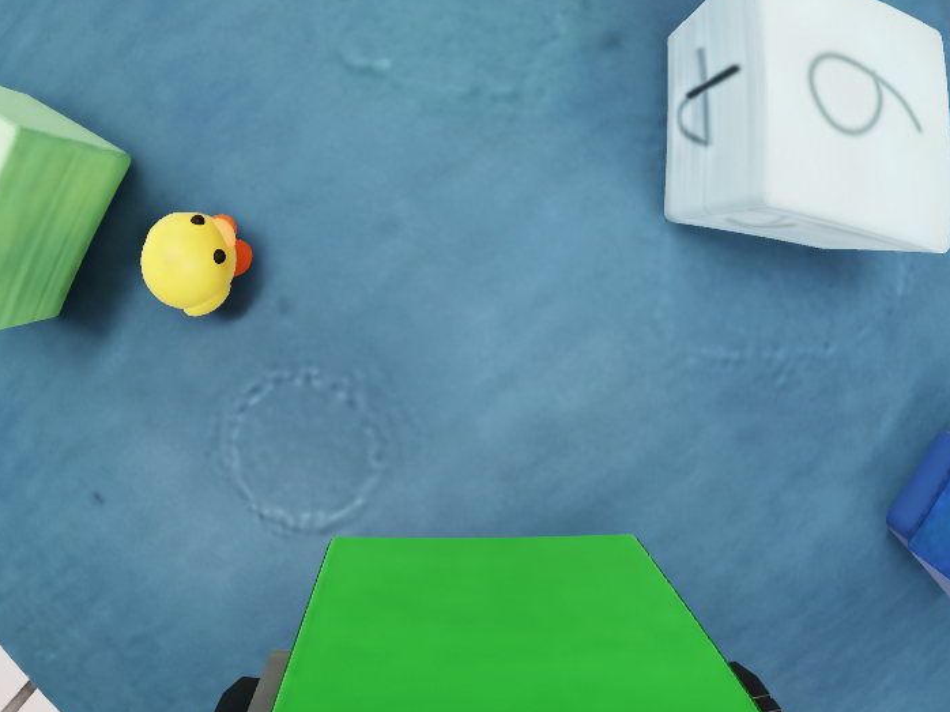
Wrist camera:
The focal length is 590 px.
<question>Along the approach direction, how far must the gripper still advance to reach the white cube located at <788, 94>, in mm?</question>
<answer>It's 45 millimeters.</answer>
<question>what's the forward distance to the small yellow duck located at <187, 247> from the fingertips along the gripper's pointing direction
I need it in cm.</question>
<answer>Close to 9.0 centimeters.</answer>
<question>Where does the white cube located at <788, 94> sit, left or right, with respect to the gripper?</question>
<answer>That's right.</answer>
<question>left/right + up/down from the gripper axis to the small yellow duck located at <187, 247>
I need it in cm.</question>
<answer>It's 8.5 centimeters to the left and 8.2 centimeters up in the gripper's frame.</answer>
